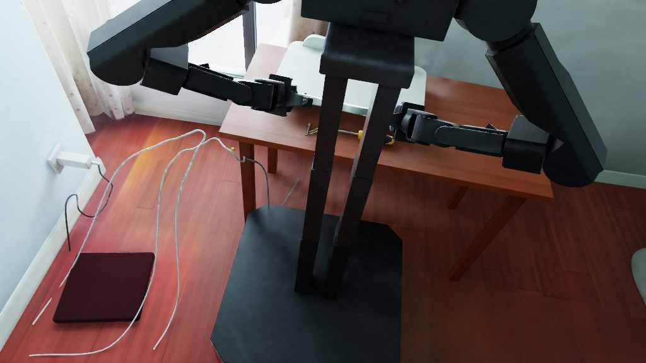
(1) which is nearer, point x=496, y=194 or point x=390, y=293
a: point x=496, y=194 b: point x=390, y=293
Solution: b
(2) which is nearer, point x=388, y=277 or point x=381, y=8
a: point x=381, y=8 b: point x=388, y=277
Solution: a
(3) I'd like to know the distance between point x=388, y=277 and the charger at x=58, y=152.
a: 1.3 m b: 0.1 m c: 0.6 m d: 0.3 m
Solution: a
